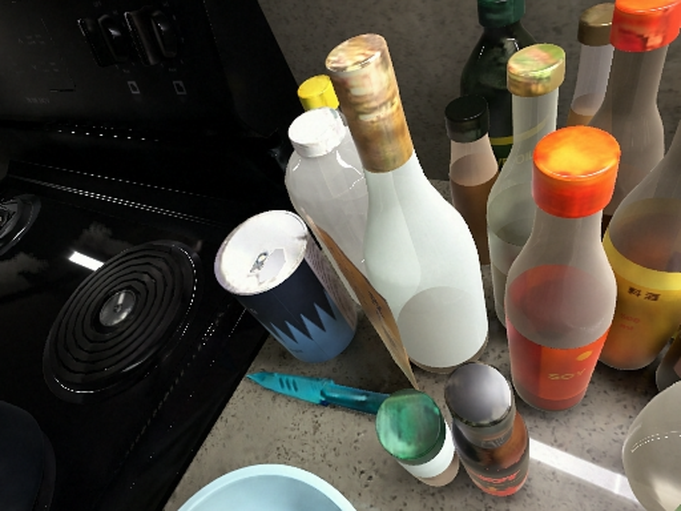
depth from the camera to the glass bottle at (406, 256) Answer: 26.0 centimeters.
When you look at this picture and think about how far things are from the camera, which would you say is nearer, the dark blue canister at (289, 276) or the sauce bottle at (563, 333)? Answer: The sauce bottle.
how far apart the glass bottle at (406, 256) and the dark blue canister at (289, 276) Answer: 10.5 centimeters.
